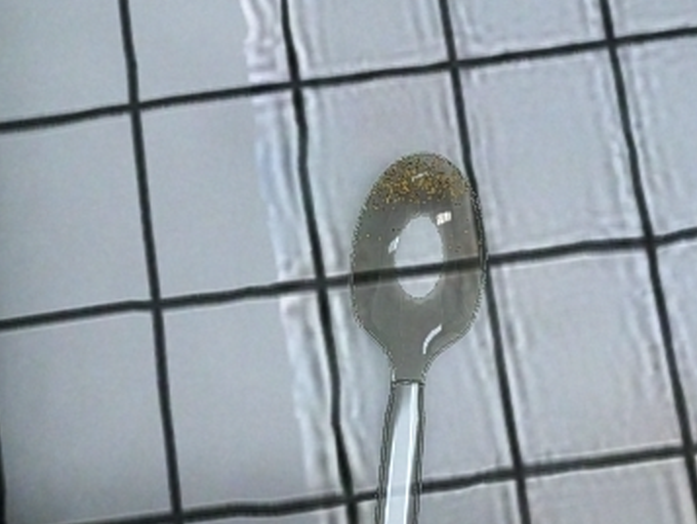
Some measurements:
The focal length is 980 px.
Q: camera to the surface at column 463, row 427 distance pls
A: about 21.7 centimetres
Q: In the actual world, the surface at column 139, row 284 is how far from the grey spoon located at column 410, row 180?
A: about 6.7 centimetres
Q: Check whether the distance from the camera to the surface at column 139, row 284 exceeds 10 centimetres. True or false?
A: true
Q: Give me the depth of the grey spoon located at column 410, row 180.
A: about 22.3 centimetres
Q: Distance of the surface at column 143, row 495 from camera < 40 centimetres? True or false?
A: true
